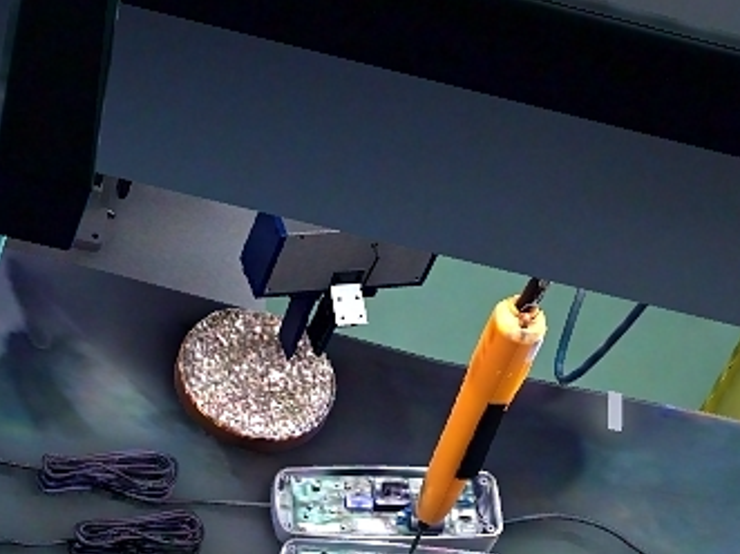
Where along the depth axis is the grey circuit board case at (383, 508), counting from the camera? Give it in m. Number only.
Answer: 2.99
between the spot at pixel (97, 260) and the spot at pixel (530, 199) which is further from camera
Answer: spot at pixel (97, 260)
Estimate the real-world distance between the grey circuit board case at (383, 508) and the spot at pixel (103, 456). Give it in m. Number only.
Answer: 0.24
Say the depth of the spot at pixel (159, 18). Give it in m. Number only.
Answer: 1.52
What is the depth value of the spot at pixel (103, 456)? Give it in m. Number only.
Answer: 2.95
